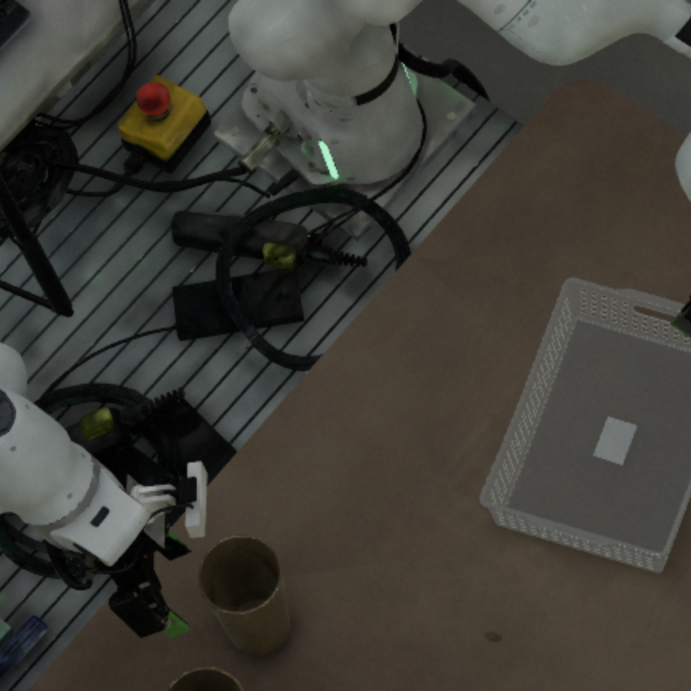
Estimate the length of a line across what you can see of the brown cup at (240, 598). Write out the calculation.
True size ≈ 8.3 cm
Edges: (216, 615), (282, 572)
Apparent size = √((282 - 216)² + (615 - 572)²) = 79 px
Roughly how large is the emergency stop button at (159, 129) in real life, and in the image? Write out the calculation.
True size ≈ 12.2 cm
Edges: (129, 174), (186, 89)
Apparent size = √((186 - 129)² + (174 - 89)²) = 102 px
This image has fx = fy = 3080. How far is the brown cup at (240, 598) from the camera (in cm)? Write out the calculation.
Depth = focal length × true size / apparent size = 3080 × 8.3 / 79 = 323.6 cm
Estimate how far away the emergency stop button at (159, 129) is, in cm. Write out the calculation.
Depth = focal length × true size / apparent size = 3080 × 12.2 / 102 = 368.4 cm
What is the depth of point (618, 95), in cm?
356.7
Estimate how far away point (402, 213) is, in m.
3.684
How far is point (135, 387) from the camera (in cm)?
360.2
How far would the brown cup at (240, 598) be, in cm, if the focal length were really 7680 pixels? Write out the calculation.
Depth = focal length × true size / apparent size = 7680 × 8.3 / 79 = 806.9 cm
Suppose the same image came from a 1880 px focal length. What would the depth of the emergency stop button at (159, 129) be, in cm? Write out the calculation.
Depth = focal length × true size / apparent size = 1880 × 12.2 / 102 = 224.9 cm
